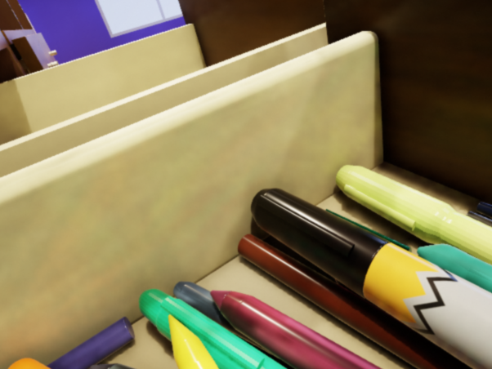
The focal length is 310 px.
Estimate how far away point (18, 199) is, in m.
0.092
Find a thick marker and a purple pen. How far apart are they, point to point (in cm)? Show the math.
Thick marker: pixel (449, 308), depth: about 7.8 cm
Purple pen: pixel (73, 364), depth: about 10.9 cm
Difference across the image: about 11.8 cm
Depth difference = 10.9 - 7.8 = 3.1 cm
Distance = sqrt(difference across the image^2 + depth difference^2) = sqrt(11.8^2 + 3.1^2) = 12.2 cm
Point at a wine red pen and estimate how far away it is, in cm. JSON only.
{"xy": [302, 345], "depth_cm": 8.6}
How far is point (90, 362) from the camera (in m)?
0.111
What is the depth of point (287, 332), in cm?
9.0
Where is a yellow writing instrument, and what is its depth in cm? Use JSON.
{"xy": [205, 367], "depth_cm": 7.1}
